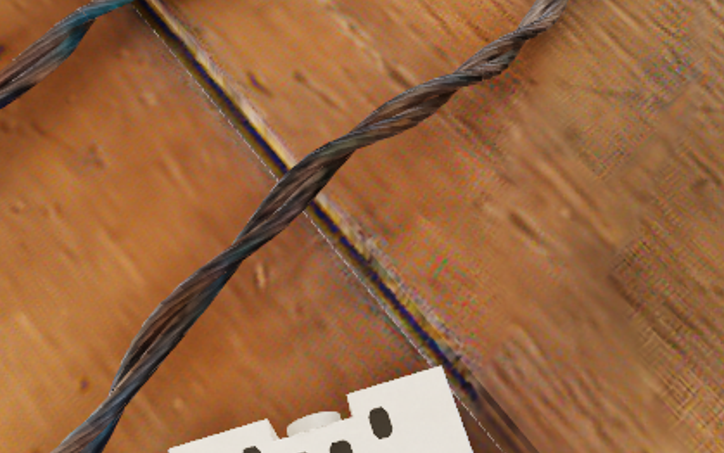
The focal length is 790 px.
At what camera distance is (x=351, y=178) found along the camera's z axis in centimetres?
13.7

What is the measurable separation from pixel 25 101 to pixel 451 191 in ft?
0.25

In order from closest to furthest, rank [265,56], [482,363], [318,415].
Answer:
[318,415]
[482,363]
[265,56]

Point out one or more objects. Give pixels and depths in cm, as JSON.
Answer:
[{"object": "dark twisted cable", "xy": [291, 192], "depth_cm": 11.0}]

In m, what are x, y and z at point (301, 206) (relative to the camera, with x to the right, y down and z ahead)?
(-0.008, -0.003, 0.110)

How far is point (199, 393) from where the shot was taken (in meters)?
0.12

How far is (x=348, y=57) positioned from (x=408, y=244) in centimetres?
3.7

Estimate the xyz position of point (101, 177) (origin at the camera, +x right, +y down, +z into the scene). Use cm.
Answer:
(-4.5, -0.8, 13.7)

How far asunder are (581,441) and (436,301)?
3.2cm

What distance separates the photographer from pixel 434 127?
0.14m

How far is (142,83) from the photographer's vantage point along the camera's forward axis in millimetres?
144

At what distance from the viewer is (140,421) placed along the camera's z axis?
0.12 meters

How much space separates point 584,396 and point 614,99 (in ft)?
0.18

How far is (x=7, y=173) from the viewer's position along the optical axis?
0.451 feet

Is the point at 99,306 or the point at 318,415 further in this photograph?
the point at 99,306

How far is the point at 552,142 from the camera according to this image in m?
0.14

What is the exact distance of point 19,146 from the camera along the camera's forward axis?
13.9cm

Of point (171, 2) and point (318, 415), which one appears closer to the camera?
point (318, 415)
